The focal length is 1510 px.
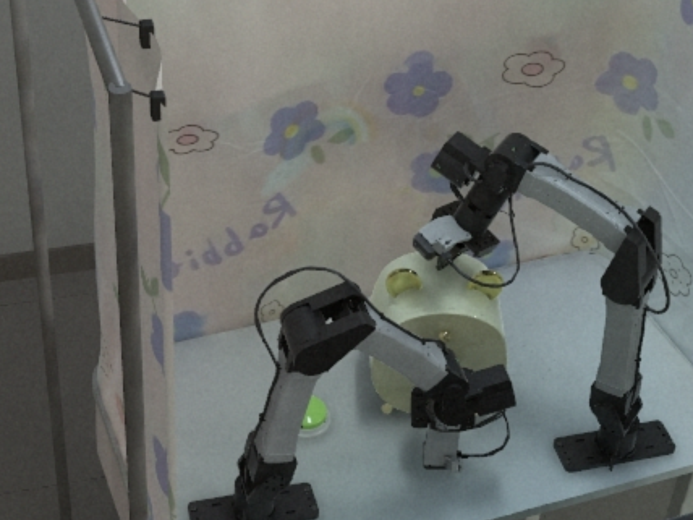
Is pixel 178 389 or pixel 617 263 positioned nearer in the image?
pixel 617 263

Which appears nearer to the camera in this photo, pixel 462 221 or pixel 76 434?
pixel 462 221

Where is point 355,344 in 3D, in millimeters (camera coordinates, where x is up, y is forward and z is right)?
(-118, 2120, 13)

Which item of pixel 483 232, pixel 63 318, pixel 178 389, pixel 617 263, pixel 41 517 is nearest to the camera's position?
pixel 617 263

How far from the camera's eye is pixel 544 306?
2.786 m

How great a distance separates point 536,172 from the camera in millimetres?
2256

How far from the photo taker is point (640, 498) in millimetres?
3420

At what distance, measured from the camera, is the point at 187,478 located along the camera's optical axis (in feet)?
7.972

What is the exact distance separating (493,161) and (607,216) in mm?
192

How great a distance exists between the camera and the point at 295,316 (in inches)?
84.42

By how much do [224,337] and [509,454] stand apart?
54.7 centimetres

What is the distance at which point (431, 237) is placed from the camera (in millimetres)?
2348

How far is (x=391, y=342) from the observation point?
2166 millimetres

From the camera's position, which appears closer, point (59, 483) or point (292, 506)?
point (292, 506)

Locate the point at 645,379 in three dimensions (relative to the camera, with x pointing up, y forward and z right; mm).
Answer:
(-212, 2661, 528)

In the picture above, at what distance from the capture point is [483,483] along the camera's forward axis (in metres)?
2.460

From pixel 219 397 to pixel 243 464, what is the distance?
0.240 meters

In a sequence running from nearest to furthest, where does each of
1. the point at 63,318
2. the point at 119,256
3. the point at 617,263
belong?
1. the point at 119,256
2. the point at 617,263
3. the point at 63,318

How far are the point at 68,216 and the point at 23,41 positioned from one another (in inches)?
62.67

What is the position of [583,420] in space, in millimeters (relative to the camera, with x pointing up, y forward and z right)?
(-274, 2579, 406)

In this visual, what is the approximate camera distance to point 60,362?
11.894ft

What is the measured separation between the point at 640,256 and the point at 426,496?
1.755 ft

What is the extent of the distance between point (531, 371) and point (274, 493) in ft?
1.927
